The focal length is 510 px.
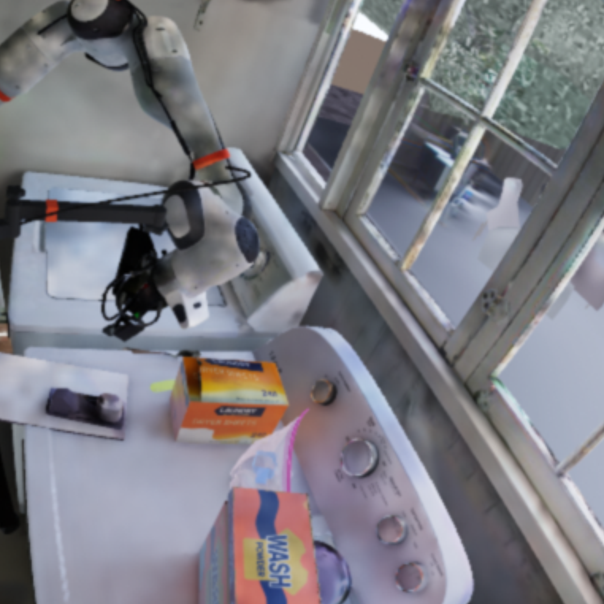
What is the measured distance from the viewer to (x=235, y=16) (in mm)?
1362

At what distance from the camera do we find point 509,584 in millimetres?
863

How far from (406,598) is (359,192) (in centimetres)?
104.5

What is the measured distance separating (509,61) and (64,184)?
49.92 inches

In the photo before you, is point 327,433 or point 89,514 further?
point 327,433

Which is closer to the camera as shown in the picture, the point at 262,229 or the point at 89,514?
the point at 89,514

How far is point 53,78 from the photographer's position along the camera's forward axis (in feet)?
4.16

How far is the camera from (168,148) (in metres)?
1.58

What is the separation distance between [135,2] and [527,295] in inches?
50.25

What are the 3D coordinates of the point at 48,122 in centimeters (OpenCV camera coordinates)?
(-77.7, -55.0, 135.3)

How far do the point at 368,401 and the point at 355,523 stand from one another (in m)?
0.22

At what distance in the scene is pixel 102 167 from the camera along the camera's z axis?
5.026 feet

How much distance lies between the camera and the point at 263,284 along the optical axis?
3.946 feet

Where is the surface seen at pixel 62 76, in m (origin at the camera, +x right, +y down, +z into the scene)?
(-0.703, -0.666, 1.277)

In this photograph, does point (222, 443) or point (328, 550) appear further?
point (222, 443)

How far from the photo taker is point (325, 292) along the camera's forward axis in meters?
1.50

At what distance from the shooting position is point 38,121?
1336 millimetres
